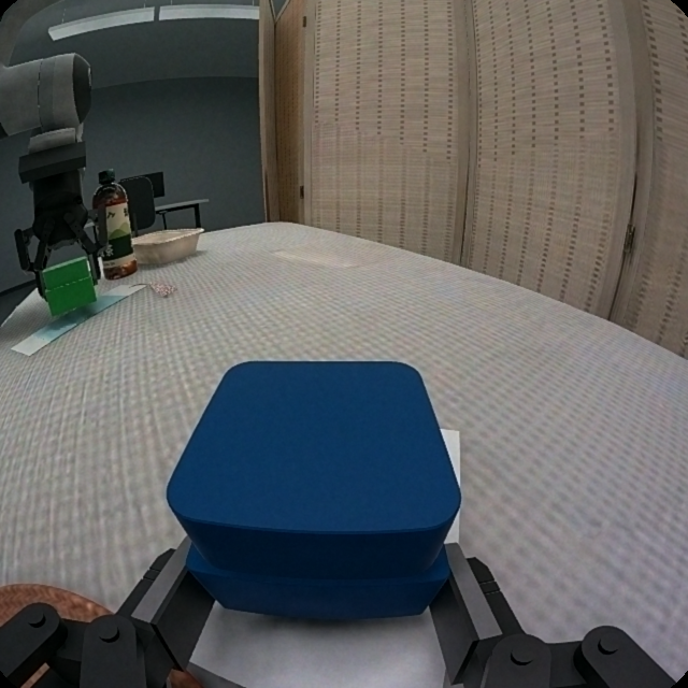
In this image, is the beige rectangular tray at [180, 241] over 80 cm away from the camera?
no
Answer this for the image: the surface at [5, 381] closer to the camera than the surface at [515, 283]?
yes
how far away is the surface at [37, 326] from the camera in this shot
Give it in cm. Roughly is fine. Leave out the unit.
30
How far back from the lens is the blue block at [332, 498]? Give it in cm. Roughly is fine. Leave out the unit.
6
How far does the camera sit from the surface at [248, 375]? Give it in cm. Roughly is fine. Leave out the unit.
10
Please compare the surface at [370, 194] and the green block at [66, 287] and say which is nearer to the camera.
green block at [66, 287]
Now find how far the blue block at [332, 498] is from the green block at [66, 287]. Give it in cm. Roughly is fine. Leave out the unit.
40
